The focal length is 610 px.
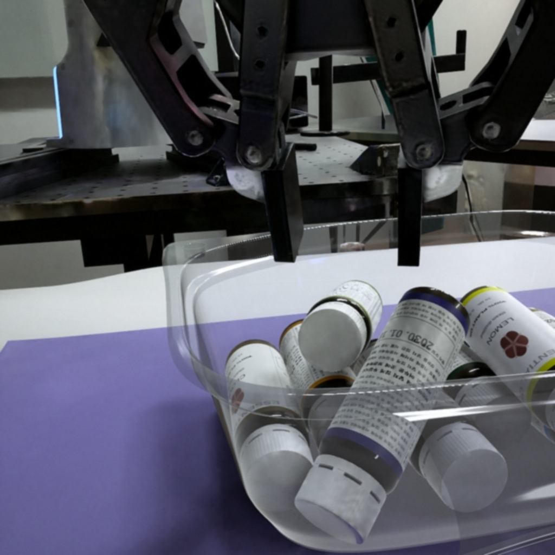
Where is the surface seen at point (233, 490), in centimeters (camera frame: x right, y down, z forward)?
(-1.4, 6.8, 19.5)

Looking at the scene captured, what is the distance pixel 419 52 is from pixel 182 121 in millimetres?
73

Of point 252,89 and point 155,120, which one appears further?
point 155,120

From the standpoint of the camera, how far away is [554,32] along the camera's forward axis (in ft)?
0.491

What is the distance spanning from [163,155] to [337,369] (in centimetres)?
73.5

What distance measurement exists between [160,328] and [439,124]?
0.205m

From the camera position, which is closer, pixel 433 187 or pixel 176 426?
pixel 433 187

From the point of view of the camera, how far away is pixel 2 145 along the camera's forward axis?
1.158 metres

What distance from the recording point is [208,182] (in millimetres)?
602

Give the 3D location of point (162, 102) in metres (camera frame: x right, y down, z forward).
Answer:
(-0.034, -0.053, 0.183)

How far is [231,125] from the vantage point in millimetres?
190

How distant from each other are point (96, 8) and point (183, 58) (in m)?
0.029

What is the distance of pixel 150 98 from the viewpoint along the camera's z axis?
0.601 feet

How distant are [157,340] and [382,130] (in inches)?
65.29

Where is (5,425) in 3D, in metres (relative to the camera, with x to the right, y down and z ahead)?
(-0.107, 0.058, 0.239)

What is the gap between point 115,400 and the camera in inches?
10.05

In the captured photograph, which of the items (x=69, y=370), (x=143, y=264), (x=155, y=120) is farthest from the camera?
(x=143, y=264)

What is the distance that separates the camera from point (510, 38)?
0.167 metres

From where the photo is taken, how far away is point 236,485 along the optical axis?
0.647 ft

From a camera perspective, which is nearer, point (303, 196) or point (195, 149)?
point (195, 149)

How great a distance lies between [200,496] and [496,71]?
0.158 metres

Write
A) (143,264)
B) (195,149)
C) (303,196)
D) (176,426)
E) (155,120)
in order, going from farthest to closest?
1. (143,264)
2. (155,120)
3. (303,196)
4. (176,426)
5. (195,149)

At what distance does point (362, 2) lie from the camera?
0.151 m
